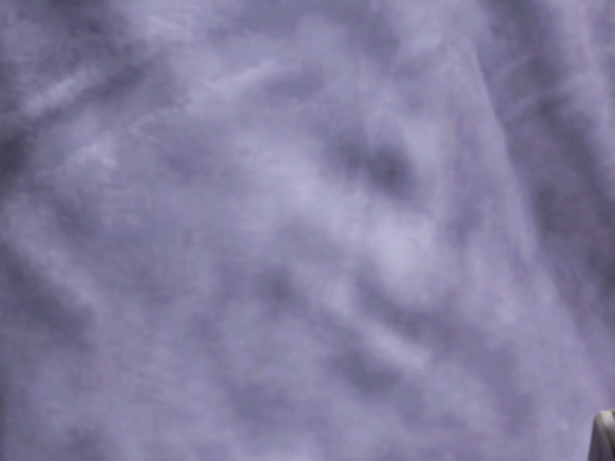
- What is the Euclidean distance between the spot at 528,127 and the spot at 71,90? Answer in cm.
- It comes to 8.0 cm.
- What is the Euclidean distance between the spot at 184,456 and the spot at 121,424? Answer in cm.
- It comes to 1.2 cm.
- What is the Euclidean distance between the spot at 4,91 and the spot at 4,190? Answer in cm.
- It comes to 1.8 cm.
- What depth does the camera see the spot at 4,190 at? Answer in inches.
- I'd estimate 8.8 in.
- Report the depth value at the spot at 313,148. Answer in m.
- Its depth is about 0.207 m.
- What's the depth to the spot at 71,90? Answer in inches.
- 8.5 in or so.
